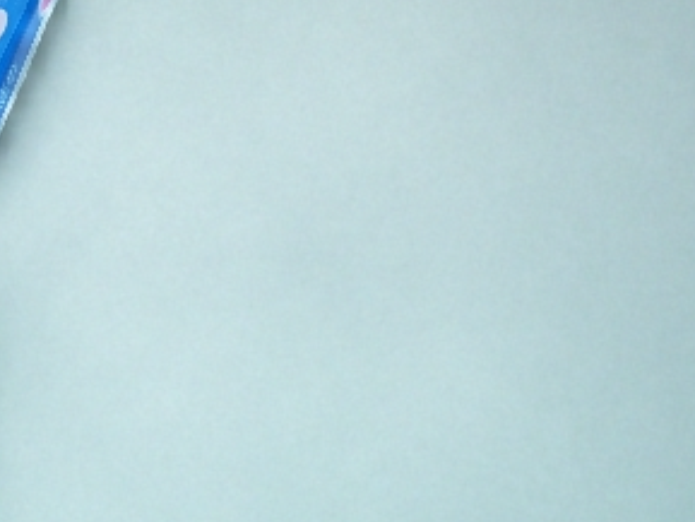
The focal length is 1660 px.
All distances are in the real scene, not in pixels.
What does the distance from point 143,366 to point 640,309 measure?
26.2 centimetres

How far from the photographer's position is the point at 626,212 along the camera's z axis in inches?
35.47

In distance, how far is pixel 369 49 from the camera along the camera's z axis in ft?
3.020

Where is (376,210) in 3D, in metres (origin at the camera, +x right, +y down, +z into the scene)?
(0.015, -0.027, 0.889)

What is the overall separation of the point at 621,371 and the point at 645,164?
0.387 feet

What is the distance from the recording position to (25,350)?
84.6 centimetres

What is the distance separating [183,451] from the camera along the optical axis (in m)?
0.836

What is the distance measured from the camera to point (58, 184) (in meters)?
0.878

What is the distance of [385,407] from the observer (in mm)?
853

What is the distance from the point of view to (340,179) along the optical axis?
893mm

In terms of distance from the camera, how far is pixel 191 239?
2.868ft

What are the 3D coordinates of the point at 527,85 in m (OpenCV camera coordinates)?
(0.099, -0.097, 0.921)

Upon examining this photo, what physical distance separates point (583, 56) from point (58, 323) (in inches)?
12.79

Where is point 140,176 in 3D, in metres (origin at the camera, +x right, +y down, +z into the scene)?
(-0.111, -0.045, 0.884)

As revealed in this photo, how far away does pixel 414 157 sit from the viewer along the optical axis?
2.956 ft

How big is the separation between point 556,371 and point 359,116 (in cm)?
17.4

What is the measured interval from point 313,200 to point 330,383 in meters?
0.101
